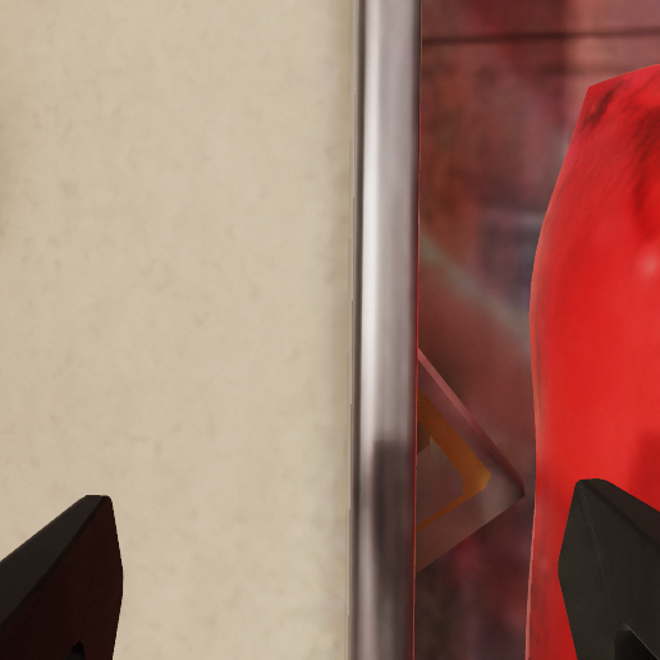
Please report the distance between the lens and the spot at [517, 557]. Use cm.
33.1 cm

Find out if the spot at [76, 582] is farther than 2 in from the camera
yep

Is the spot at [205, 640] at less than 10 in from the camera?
yep

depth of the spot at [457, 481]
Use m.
0.202 m

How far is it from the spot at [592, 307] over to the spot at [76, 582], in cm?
11.7 cm

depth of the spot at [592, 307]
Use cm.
15.1 cm

